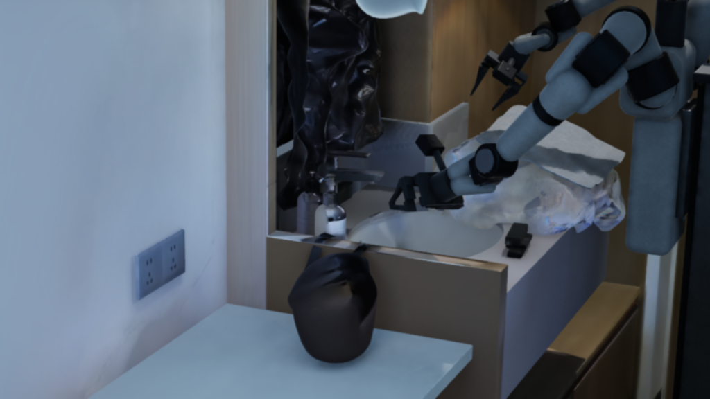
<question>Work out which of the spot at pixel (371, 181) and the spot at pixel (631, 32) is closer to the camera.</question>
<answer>The spot at pixel (631, 32)</answer>
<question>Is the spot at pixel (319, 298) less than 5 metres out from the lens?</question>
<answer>Yes</answer>
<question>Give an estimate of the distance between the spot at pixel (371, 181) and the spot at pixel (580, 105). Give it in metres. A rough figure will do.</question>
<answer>0.7 metres</answer>
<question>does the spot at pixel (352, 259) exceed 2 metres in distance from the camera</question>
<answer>Yes</answer>
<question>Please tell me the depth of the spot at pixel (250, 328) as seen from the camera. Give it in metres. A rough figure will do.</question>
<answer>2.9 metres</answer>
